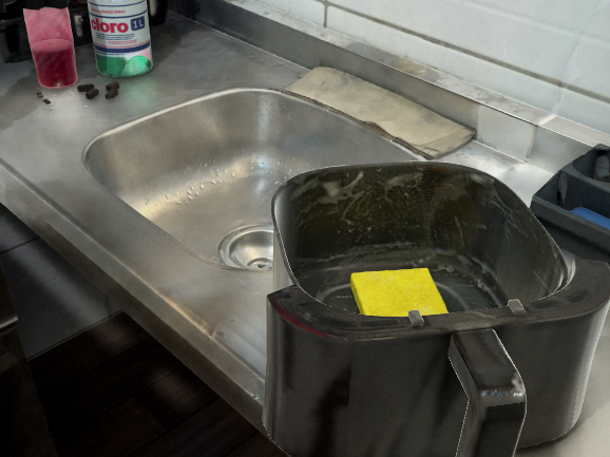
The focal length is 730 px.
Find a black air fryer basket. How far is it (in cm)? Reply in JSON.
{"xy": [451, 212], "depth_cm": 75.9}
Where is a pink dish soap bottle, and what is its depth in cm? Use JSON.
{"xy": [48, 56], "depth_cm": 110.5}
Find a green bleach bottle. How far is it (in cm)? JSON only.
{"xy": [114, 25], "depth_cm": 112.8}
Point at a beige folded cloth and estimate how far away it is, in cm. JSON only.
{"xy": [365, 95], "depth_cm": 112.9}
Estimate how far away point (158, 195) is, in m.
1.113
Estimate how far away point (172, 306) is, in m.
0.718
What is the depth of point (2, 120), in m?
1.048
